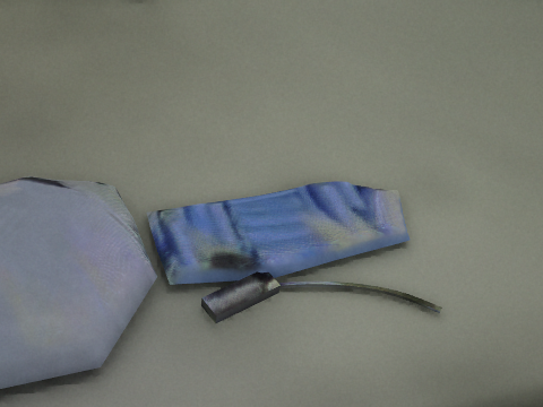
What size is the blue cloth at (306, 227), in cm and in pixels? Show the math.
Actual size ≈ 21.8 cm
Endpoints: (158, 254), (402, 211)
Apparent size = sqrt((402 - 158)^2 + (254 - 211)^2) = 248 px
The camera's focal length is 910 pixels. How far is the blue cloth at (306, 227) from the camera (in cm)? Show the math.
Depth = focal length * actual size / apparent size = 910 * 21.8 / 248 = 80.0 cm
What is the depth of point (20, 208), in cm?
71.4
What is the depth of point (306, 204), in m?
0.79
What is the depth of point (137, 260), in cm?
70.5
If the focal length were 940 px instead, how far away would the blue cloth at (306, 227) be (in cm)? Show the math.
Depth = focal length * actual size / apparent size = 940 * 21.8 / 248 = 82.6 cm
